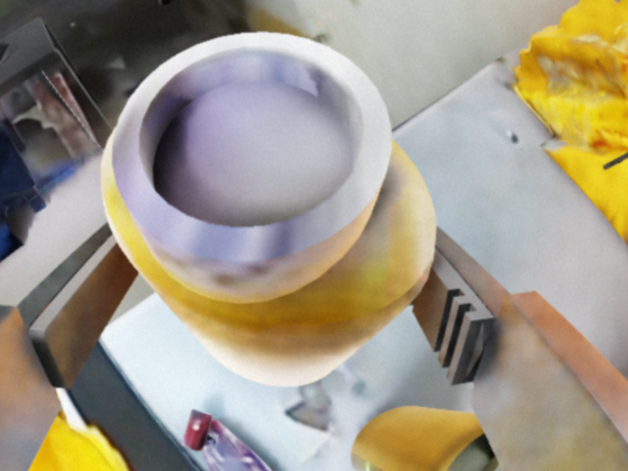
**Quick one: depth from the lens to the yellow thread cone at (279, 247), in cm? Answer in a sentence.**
The depth of the yellow thread cone at (279, 247) is 3.9 cm.

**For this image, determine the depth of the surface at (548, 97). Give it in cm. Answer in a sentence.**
In camera coordinates, the surface at (548, 97) has a depth of 27.7 cm.

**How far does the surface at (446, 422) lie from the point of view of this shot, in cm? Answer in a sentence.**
From the lens, the surface at (446, 422) is about 11.9 cm away.

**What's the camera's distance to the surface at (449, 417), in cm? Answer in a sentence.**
The camera is separated from the surface at (449, 417) by 12.3 cm.

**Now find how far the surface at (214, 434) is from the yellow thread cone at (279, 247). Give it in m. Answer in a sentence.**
The vector from the yellow thread cone at (279, 247) to the surface at (214, 434) has a length of 0.171 m.

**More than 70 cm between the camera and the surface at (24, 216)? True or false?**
True

